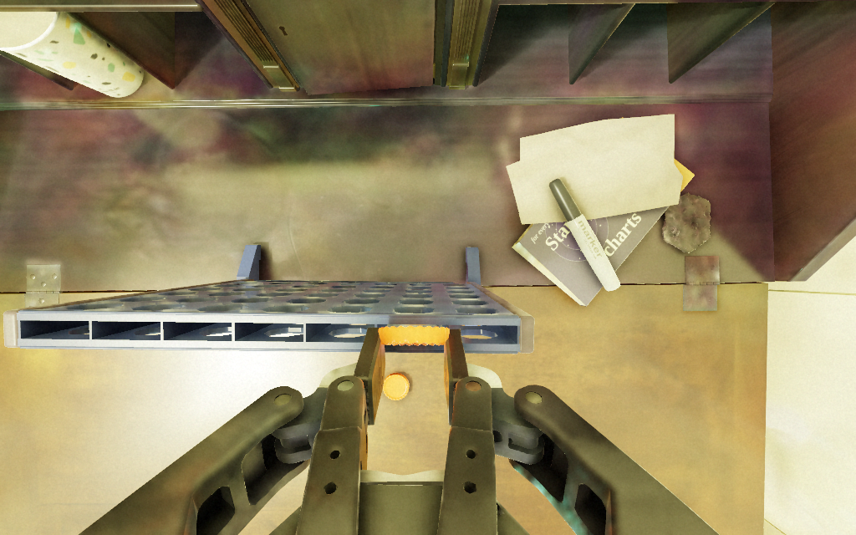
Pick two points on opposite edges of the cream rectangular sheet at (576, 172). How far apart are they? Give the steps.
Physical span ≈ 18.1 cm
Opposite edges: (511, 183), (673, 156)
Span in the image = √((673 - 511)² + (183 - 156)²) = 164 px
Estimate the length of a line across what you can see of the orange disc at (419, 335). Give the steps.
Physical span ≈ 3.0 cm
Opposite edges: (379, 335), (448, 335)
Span in the image = 448 - 379 = 69 px
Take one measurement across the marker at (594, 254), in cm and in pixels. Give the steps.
Physical span ≈ 8.8 cm
Opposite edges: (575, 219), (614, 289)
Span in the image = √((614 - 575)² + (289 - 219)²) = 80 px
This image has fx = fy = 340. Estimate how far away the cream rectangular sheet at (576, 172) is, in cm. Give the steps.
Depth = focal length · physical span / span in the image = 340 · 18.1 / 164 = 37.5 cm
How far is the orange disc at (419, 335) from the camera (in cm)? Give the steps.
Depth = focal length · physical span / span in the image = 340 · 3.0 / 69 = 14.8 cm
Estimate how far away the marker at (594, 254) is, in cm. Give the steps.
Depth = focal length · physical span / span in the image = 340 · 8.8 / 80 = 37.4 cm
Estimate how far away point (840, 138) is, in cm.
34.9
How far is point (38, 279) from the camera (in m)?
0.414
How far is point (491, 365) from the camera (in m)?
0.419
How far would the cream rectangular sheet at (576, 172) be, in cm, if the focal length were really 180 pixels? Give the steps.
Depth = focal length · physical span / span in the image = 180 · 18.1 / 164 = 19.9 cm
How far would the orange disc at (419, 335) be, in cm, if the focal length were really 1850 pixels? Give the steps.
Depth = focal length · physical span / span in the image = 1850 · 3.0 / 69 = 80.4 cm
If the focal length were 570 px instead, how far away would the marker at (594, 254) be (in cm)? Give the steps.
Depth = focal length · physical span / span in the image = 570 · 8.8 / 80 = 62.7 cm
